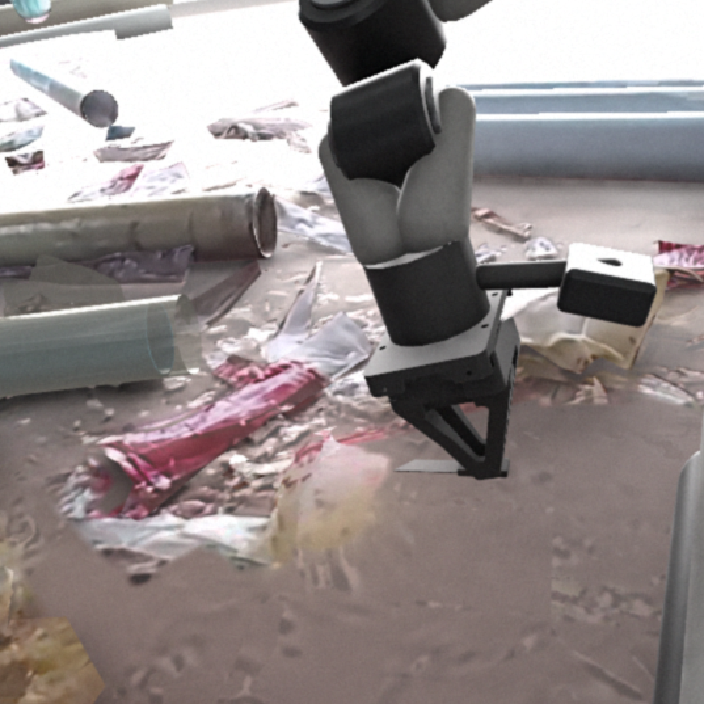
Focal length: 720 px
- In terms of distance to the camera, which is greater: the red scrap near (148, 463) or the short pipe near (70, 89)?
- The short pipe
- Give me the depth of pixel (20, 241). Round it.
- Around 102 cm
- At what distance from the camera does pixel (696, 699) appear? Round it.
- Around 21 cm
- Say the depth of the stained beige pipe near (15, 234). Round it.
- Around 102 cm
